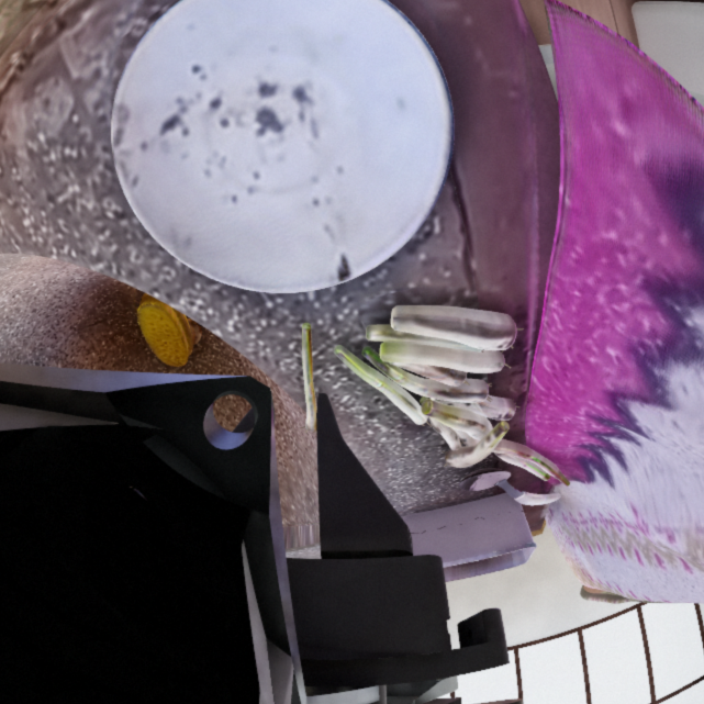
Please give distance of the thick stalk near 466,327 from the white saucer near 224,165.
It's about 0.112 meters.
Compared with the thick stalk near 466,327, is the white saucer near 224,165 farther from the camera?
No
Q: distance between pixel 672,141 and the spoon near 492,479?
Looks like 0.277 meters.
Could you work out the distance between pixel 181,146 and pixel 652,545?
roughly 0.325 meters
